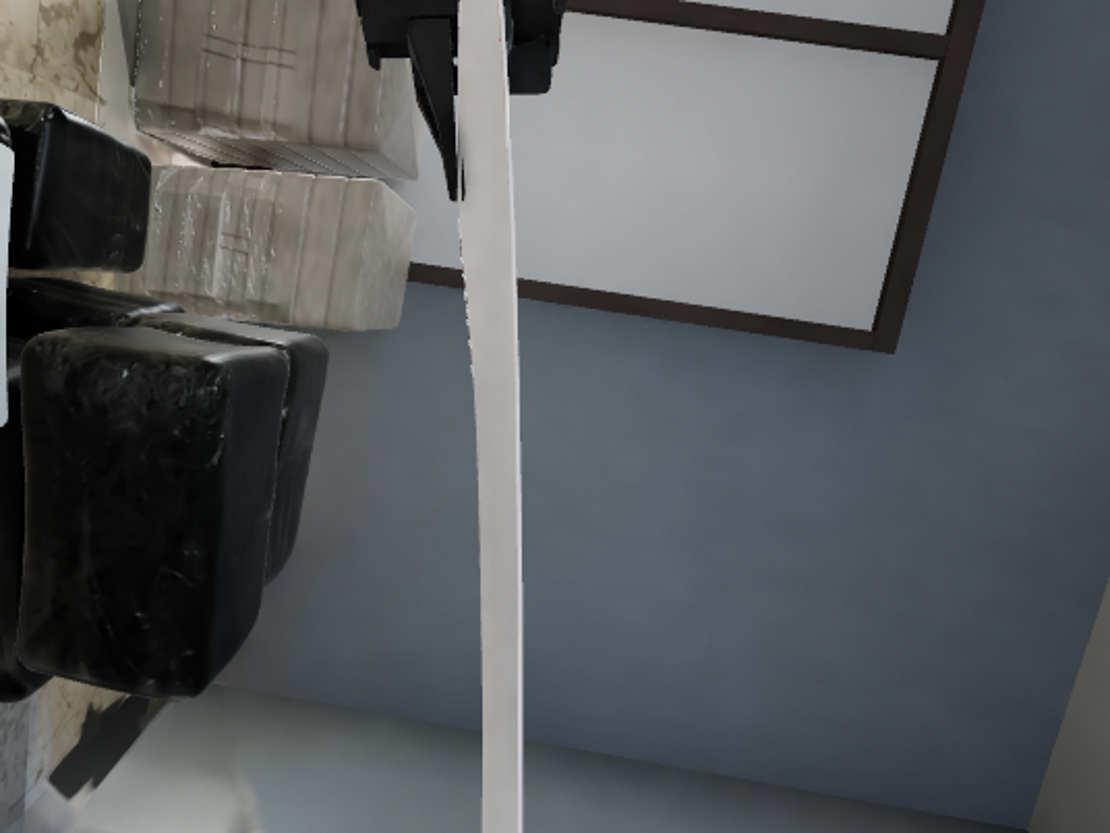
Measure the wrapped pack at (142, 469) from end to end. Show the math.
Actual size ~ 40.4 cm
Opposite edges: (115, 691), (159, 330)
Apparent size = sqrt((159 - 115)**2 + (691 - 330)**2) = 364 px
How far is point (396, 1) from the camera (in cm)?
39.5
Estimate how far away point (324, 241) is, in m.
1.950
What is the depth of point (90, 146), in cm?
135.7
